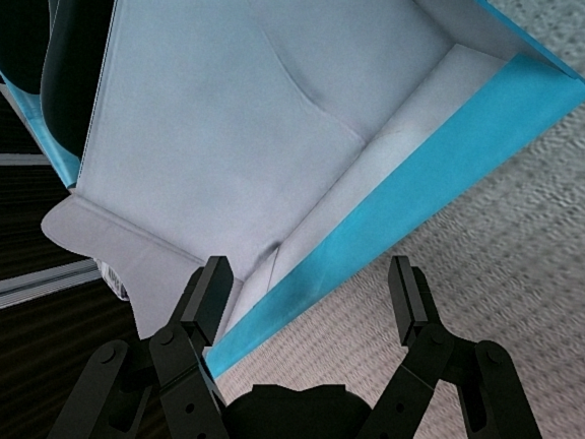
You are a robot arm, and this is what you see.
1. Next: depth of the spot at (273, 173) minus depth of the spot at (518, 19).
~0.101 meters
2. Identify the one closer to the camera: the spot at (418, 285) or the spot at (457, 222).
the spot at (418, 285)
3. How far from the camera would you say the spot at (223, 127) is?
~0.223 meters
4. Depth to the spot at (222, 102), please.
~0.212 meters
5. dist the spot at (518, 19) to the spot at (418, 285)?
~0.163 meters
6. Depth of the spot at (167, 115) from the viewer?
~0.230 meters
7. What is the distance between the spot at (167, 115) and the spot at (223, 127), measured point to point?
~0.048 meters
